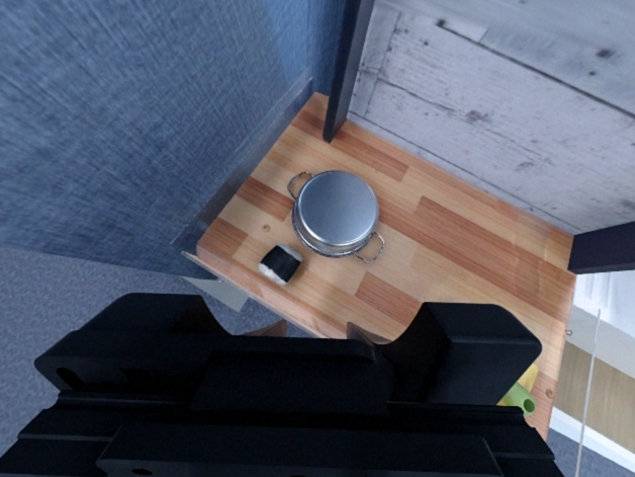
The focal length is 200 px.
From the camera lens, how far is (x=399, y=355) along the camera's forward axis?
0.06 metres

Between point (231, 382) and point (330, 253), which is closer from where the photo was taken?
point (231, 382)

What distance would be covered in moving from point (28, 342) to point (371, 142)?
1220mm

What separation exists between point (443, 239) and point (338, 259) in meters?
0.13

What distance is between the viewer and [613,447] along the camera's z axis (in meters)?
0.29

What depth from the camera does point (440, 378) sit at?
45 millimetres

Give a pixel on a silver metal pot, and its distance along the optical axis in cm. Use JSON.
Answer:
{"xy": [352, 213], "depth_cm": 20.8}

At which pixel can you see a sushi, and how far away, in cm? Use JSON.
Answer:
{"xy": [286, 257], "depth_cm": 18.8}

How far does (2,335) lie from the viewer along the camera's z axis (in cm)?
69.5

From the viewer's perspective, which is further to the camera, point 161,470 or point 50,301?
point 50,301

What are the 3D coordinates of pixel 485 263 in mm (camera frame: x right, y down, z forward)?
(195, 29, 233)

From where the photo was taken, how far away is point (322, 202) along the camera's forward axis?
20.9 centimetres

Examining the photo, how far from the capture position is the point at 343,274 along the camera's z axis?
0.22 meters

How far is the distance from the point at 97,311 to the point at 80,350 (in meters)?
1.04

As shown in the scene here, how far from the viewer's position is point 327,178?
21.7 centimetres

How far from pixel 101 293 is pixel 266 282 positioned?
91.8cm

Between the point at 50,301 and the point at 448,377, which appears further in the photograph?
the point at 50,301

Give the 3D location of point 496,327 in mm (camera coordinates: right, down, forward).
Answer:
(37, 18, 42)

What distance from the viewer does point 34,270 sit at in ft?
2.48
